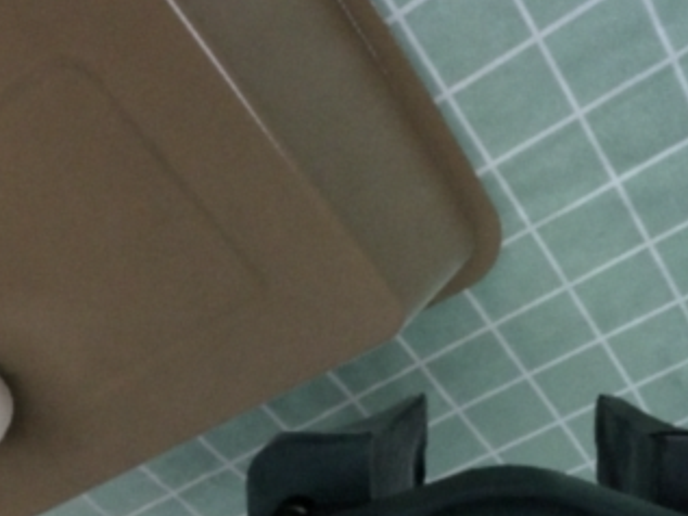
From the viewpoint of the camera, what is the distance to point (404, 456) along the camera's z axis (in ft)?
0.495

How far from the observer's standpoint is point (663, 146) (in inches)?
9.35

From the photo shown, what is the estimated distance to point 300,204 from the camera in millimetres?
198

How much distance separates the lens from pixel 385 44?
0.251 meters

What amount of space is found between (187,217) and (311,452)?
116 millimetres

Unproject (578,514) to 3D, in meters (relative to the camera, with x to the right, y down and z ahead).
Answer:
(0.037, 0.039, 0.080)

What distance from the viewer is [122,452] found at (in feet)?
0.872

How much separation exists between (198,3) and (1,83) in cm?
6.4

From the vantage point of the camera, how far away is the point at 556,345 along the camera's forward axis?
29.7cm

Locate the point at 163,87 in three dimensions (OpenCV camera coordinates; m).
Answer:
(-0.048, -0.052, 0.192)

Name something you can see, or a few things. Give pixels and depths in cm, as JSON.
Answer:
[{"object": "brown box", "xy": [103, 207], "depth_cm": 21.8}]

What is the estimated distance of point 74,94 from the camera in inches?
7.96

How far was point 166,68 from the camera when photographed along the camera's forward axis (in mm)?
189
